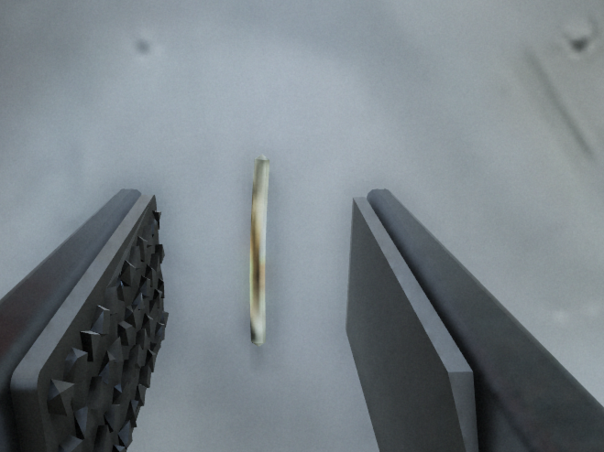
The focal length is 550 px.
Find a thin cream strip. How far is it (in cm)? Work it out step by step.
Location: (263, 164)
Edges: (256, 345), (260, 154)
Apparent size = sqrt((260 - 256)^2 + (345 - 154)^2) = 191 px
Real size: about 4.2 cm
Depth = focal length * real size / apparent size = 550 * 4.2 / 191 = 12.1 cm
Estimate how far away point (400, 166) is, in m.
0.123
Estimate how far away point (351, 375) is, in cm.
12.9
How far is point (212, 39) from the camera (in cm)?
11.6
